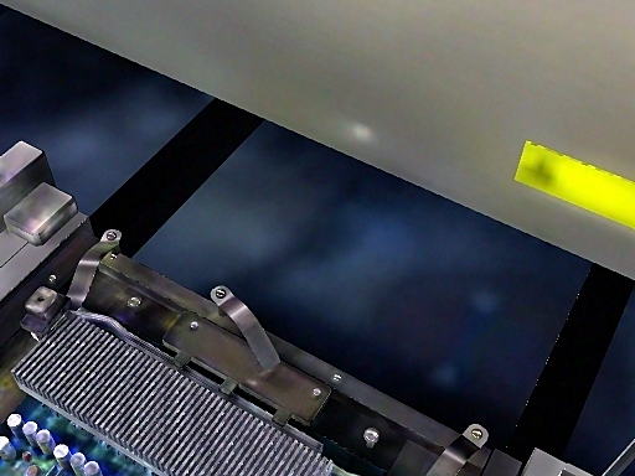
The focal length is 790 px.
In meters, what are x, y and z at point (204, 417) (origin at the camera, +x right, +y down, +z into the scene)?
(-0.059, 0.094, 0.413)

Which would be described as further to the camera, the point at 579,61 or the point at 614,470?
the point at 614,470

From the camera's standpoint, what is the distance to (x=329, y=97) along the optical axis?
28.9 cm

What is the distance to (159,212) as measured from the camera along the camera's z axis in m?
0.587

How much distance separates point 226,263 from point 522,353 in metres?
0.268

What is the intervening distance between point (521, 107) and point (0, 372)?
358mm

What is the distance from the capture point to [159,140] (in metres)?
0.810

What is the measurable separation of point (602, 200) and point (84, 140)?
650 mm

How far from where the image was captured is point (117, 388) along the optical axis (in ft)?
1.385

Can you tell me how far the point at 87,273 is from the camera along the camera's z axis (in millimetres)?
470

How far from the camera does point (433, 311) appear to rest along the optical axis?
26.83 inches

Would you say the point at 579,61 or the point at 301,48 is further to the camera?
the point at 301,48

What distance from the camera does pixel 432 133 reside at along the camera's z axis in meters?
0.274

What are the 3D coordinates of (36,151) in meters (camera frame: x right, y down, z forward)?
(-0.187, -0.057, 0.526)

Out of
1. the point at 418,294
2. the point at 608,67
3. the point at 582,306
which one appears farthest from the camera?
the point at 418,294

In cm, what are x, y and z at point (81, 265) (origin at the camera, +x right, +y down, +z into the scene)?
(-14.1, 1.7, 47.3)

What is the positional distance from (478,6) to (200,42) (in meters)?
0.119

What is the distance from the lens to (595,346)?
503 millimetres

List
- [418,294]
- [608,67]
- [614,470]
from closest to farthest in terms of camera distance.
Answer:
[608,67] < [614,470] < [418,294]

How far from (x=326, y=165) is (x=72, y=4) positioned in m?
0.474

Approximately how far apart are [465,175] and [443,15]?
6.2 centimetres

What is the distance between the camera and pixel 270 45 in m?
0.287

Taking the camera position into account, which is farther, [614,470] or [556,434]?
[556,434]
